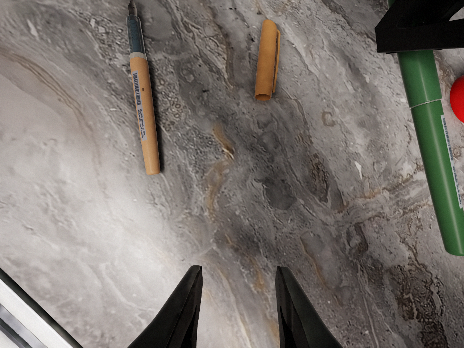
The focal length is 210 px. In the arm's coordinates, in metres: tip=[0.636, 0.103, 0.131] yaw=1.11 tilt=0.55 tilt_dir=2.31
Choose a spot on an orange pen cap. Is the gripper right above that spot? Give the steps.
Orange pen cap: pixel (267, 44)
Going straight down, the gripper lands at: (222, 241)
Gap right in the image ≈ 0.030 m
Gap up in the image ≈ 0.148 m
Image right, in the arm's axes = (cos(yaw), sin(yaw)) = (cos(1.11), sin(1.11)) = (0.445, 0.896)
Image up, in the arm's axes = (-sin(yaw), cos(yaw)) = (-0.896, 0.445)
Move = gap right · image right + gap up · image up = 0.030 · (0.445, 0.896) + 0.148 · (-0.896, 0.445) = (-0.119, 0.093) m
New position = tip + move = (0.636, 0.103) + (-0.119, 0.093) = (0.517, 0.196) m
Length of the move = √((-0.119)² + 0.093²) = 0.151 m
Lined up (within 0.02 m)? 0.151 ≥ 0.02, so no
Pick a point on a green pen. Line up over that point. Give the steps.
Green pen: pixel (453, 228)
Going straight down, the gripper lands at: (222, 241)
Gap right in the image ≈ 0.107 m
Gap up in the image ≈ 0.022 m
Image right, in the arm's axes = (cos(yaw), sin(yaw)) = (cos(1.11), sin(1.11)) = (0.445, 0.896)
Image up, in the arm's axes = (-sin(yaw), cos(yaw)) = (-0.896, 0.445)
Move = gap right · image right + gap up · image up = 0.107 · (0.445, 0.896) + 0.022 · (-0.896, 0.445) = (0.028, 0.106) m
New position = tip + move = (0.636, 0.103) + (0.028, 0.106) = (0.664, 0.209) m
Length of the move = √(0.028² + 0.106²) = 0.110 m
Lined up already (within 0.02 m)? 0.110 ≥ 0.02, so no
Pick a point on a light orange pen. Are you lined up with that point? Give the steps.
Light orange pen: pixel (144, 126)
Going straight down, the gripper lands at: (222, 241)
Gap right in the image ≈ -0.055 m
Gap up in the image ≈ 0.082 m
Image right, in the arm's axes = (cos(yaw), sin(yaw)) = (cos(1.11), sin(1.11)) = (0.445, 0.896)
Image up, in the arm's axes = (-sin(yaw), cos(yaw)) = (-0.896, 0.445)
Move = gap right · image right + gap up · image up = -0.055 · (0.445, 0.896) + 0.082 · (-0.896, 0.445) = (-0.098, -0.013) m
New position = tip + move = (0.636, 0.103) + (-0.098, -0.013) = (0.538, 0.090) m
Length of the move = √((-0.098)² + (-0.013)²) = 0.099 m
Lined up (within 0.02 m)? 0.099 ≥ 0.02, so no
